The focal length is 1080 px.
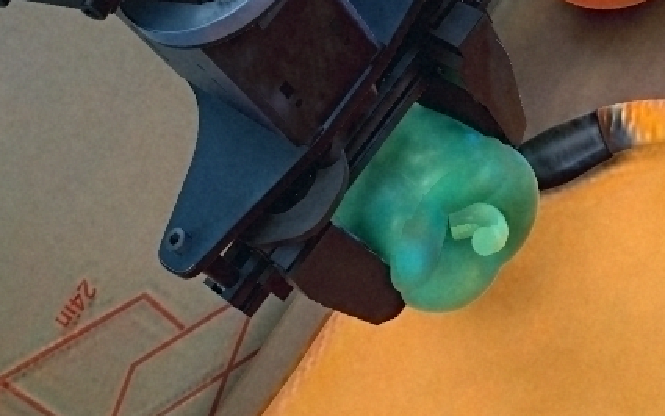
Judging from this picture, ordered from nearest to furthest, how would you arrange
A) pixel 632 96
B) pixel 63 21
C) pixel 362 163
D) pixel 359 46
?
pixel 359 46 < pixel 362 163 < pixel 63 21 < pixel 632 96

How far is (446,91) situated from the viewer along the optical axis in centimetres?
25.2

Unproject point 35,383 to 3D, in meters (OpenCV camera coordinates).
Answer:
(-0.088, 0.052, 0.325)

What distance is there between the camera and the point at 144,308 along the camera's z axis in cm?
34.0

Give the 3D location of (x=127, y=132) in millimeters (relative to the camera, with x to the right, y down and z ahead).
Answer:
(-60, -22, 319)

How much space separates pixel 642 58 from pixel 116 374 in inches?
7.61

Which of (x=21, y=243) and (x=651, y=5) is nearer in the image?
(x=21, y=243)

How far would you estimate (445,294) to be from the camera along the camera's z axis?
0.265 m

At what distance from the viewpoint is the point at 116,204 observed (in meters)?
0.324

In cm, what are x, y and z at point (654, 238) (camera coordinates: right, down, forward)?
(9.1, 0.9, 30.3)

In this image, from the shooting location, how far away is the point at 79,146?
1.022ft

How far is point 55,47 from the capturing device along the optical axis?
0.299m

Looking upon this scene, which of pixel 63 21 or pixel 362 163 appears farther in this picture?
pixel 63 21

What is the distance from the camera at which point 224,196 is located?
22.7 centimetres

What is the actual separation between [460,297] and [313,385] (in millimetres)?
90

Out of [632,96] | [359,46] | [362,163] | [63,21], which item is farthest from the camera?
[632,96]

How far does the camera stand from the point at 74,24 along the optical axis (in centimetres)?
30.1

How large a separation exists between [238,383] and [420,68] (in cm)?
15.7

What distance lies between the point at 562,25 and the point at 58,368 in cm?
19.8

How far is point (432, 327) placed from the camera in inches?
12.96

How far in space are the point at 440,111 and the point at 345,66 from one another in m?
0.056

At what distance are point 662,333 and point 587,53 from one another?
0.350ft
